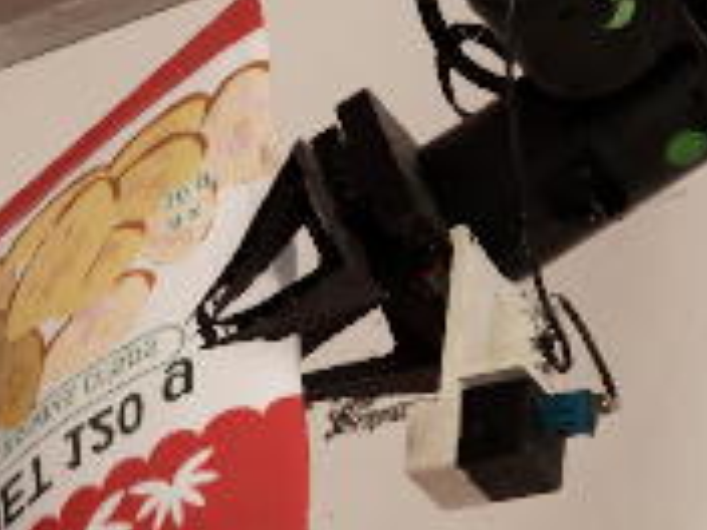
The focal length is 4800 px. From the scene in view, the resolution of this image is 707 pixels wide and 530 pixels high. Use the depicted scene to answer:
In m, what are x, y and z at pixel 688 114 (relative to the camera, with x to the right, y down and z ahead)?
(0.113, -0.051, 1.622)

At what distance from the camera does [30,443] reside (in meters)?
1.69

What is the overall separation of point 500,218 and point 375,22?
0.60 metres

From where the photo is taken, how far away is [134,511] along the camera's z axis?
1.64 metres

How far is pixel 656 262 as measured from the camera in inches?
81.13

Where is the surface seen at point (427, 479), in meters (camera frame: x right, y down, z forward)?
(0.025, 0.072, 1.599)

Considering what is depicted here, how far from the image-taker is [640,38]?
1.59 metres

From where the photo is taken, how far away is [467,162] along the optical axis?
5.370 ft

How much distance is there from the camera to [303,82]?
2224 millimetres

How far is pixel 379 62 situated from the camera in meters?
2.21

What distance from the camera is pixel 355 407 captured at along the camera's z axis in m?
2.09

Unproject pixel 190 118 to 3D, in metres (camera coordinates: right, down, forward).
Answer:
(-0.058, -0.053, 1.726)

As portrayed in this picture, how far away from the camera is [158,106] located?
1745 mm
